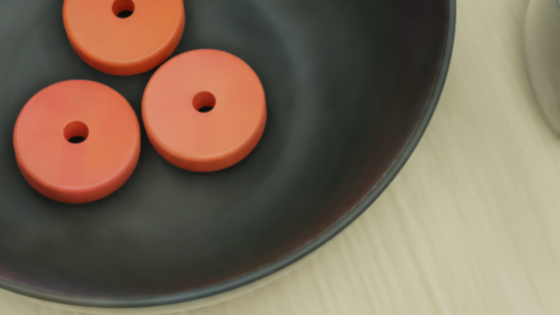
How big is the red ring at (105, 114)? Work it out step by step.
Physical span ≈ 3.6 cm
Edges: (13, 141), (139, 141)
Apparent span = 139 − 13 = 126 px
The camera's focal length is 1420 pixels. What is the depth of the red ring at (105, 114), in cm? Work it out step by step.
Depth = focal length × physical span / apparent span = 1420 × 3.6 / 126 = 40.6 cm
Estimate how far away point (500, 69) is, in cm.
43.7
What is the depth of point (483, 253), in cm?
41.5
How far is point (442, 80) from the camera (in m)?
0.362
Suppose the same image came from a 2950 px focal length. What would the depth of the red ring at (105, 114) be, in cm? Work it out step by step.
Depth = focal length × physical span / apparent span = 2950 × 3.6 / 126 = 84.3 cm
